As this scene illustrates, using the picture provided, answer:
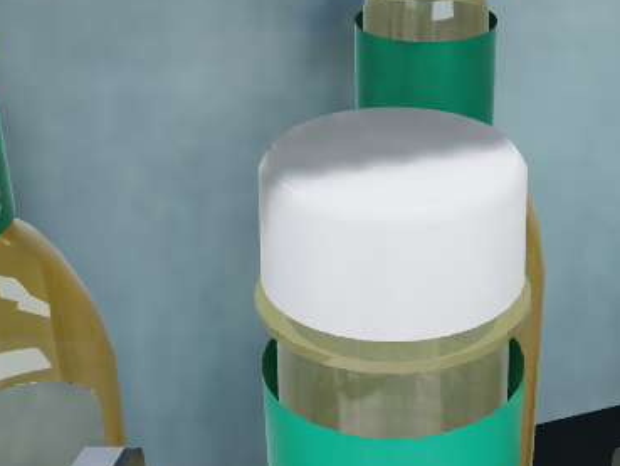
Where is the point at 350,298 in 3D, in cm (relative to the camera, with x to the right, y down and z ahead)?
(0.4, 0.7, 12.5)

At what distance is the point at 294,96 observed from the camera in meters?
0.328

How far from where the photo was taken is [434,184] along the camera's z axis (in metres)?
0.125

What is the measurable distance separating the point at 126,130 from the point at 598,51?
141 mm

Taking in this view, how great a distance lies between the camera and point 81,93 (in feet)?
1.017

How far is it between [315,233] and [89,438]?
13.9 cm

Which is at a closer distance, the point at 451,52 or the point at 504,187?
the point at 504,187

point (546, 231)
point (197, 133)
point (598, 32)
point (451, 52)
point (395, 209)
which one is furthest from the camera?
point (546, 231)

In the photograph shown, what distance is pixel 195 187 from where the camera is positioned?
33.1 cm

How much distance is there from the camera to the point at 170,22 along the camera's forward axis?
0.309 metres

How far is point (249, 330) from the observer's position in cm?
35.7

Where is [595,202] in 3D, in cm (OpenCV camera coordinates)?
(9.2, -1.0, 37.4)

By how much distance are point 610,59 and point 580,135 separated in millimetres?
25

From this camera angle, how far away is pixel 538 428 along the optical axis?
0.407m

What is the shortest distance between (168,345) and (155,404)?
0.021 m

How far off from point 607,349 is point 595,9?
0.404ft

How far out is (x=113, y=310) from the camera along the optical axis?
340mm

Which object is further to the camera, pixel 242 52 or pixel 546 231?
pixel 546 231

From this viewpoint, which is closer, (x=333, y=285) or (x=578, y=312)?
(x=333, y=285)

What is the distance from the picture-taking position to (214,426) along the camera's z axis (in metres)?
0.368

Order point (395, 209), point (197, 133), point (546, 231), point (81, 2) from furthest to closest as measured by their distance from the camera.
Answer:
point (546, 231), point (197, 133), point (81, 2), point (395, 209)

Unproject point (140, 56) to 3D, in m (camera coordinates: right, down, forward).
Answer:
(-0.044, -0.046, 0.310)
